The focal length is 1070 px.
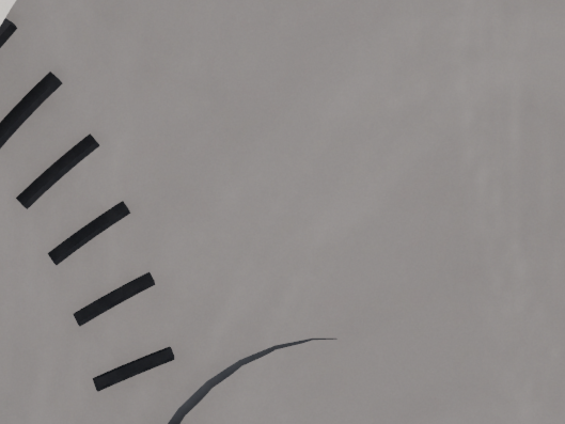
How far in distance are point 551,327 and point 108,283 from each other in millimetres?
50

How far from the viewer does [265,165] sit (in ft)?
0.396

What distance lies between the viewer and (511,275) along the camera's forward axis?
121 mm

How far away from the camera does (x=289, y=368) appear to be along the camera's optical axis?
12.7 centimetres

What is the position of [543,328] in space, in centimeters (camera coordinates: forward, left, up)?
(12.1, -3.0, -1.3)

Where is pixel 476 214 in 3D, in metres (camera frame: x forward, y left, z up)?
(0.121, -0.022, 0.000)

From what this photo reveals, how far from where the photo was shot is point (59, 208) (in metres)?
0.115

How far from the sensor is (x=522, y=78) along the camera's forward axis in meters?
0.113

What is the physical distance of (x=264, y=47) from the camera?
11.3cm

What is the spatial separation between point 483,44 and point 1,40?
4.9cm

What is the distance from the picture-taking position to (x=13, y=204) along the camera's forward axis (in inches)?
4.37

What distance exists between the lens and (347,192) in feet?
0.402

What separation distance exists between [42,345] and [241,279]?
24mm

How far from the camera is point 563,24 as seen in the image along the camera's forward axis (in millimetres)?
109

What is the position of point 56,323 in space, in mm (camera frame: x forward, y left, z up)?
(119, 25, -12)
